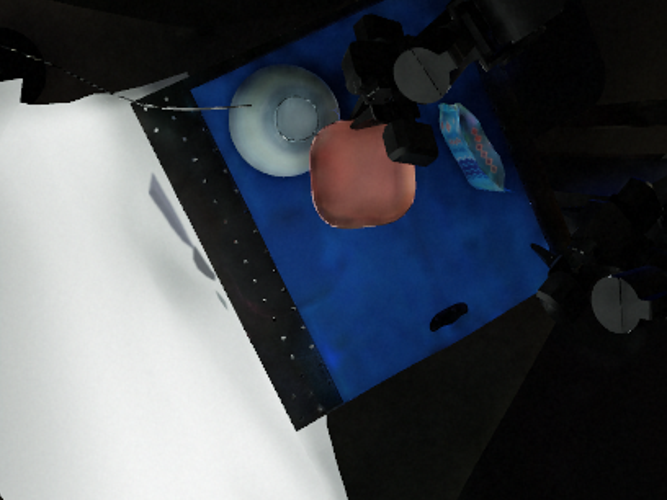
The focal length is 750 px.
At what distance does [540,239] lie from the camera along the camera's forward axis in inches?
44.37

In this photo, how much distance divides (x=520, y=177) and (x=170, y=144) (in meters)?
0.509

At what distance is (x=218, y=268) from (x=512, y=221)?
1.434ft

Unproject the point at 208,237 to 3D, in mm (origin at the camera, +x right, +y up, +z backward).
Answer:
(-164, 16, -988)

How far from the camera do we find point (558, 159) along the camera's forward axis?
1.538 metres

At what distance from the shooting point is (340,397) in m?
1.072

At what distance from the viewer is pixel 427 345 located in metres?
1.097

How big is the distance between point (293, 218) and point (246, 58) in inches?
8.67

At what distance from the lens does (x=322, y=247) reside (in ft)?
3.387

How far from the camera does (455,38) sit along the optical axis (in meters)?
0.711

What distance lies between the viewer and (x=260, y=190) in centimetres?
99.7

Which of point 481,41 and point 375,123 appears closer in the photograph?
point 481,41

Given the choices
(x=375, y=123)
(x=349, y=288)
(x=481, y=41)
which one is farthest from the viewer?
(x=349, y=288)

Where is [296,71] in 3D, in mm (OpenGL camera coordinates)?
(-47, 227, -942)

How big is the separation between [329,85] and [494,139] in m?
0.261

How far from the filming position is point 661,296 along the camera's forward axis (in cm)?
71.9

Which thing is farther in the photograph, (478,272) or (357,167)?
(478,272)
